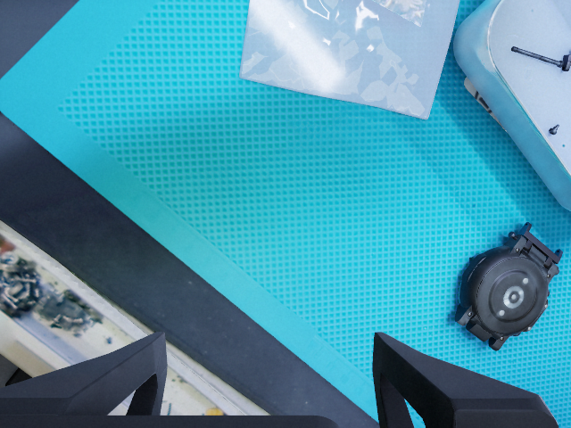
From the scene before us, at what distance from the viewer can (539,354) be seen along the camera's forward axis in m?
0.328

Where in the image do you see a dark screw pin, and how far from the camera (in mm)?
[542, 57], 289 mm

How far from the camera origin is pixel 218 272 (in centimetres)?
27.7

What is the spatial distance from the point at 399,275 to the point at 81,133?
16.0cm

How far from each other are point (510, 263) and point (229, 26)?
0.568 feet

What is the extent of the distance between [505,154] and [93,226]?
0.648 feet

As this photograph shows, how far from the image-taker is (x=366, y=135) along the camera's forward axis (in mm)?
281

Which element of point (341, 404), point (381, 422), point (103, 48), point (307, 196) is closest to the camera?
point (381, 422)

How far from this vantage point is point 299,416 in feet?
0.362

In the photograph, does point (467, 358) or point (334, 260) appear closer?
point (334, 260)

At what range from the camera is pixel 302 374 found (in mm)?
299

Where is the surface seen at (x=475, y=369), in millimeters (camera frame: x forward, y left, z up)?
(320, -99, -82)

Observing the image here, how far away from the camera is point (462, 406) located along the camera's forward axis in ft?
0.371

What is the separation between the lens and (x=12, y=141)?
0.814ft

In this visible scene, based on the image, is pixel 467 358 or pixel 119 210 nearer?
pixel 119 210

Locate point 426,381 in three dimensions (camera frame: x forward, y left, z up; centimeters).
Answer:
(12.9, -3.0, -3.5)

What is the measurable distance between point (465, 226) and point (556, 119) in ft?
0.226

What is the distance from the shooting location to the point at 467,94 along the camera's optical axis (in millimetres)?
290
